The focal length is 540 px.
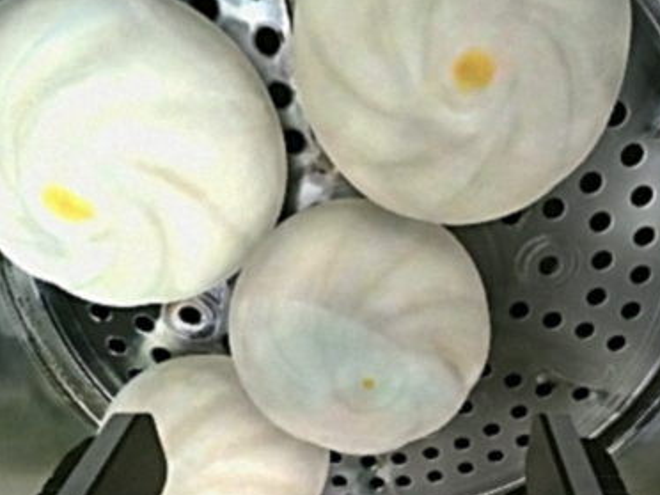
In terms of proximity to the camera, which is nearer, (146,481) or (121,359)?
(146,481)

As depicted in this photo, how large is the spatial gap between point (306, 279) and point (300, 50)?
0.173ft

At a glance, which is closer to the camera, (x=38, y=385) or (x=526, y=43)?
(x=526, y=43)

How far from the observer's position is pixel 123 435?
0.112m

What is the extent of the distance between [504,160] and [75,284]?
109 millimetres

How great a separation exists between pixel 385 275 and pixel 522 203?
38 millimetres

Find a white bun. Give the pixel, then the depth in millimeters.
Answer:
[497,59], 109 millimeters

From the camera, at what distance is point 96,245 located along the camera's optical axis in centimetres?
13.3

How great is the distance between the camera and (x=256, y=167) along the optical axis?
0.451ft

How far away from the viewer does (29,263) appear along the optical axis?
14.2 cm

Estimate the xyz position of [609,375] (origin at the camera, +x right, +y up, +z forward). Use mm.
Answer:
(105, -48, 188)

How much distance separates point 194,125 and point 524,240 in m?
0.106

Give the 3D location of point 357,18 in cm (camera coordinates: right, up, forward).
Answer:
(0.7, 4.4, 11.6)

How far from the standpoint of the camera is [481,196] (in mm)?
128

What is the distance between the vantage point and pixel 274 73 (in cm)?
16.4

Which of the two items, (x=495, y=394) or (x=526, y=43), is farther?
(x=495, y=394)

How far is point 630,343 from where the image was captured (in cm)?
18.3

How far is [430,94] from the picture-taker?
0.115 metres
